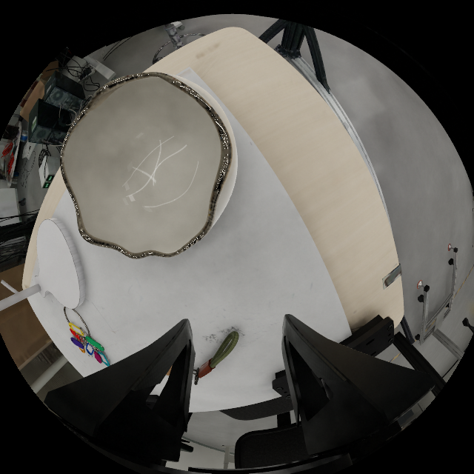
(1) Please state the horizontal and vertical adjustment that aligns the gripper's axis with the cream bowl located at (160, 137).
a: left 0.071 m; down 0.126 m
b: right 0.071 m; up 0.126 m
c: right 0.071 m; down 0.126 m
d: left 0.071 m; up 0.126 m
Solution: d
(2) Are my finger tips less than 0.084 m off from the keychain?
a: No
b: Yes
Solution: a
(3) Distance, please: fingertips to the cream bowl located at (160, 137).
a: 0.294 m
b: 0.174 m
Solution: b
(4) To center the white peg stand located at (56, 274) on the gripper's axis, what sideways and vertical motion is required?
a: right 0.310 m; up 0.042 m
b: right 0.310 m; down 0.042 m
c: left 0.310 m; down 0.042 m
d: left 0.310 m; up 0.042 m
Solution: c
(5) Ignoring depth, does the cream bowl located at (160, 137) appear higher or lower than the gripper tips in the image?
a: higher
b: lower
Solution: a
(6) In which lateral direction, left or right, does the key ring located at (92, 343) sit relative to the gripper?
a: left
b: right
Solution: a
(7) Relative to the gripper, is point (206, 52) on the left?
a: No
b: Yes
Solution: b
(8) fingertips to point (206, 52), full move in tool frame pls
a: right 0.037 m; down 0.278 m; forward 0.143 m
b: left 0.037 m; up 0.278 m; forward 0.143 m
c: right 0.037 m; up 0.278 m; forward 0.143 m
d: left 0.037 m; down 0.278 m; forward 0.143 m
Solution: b
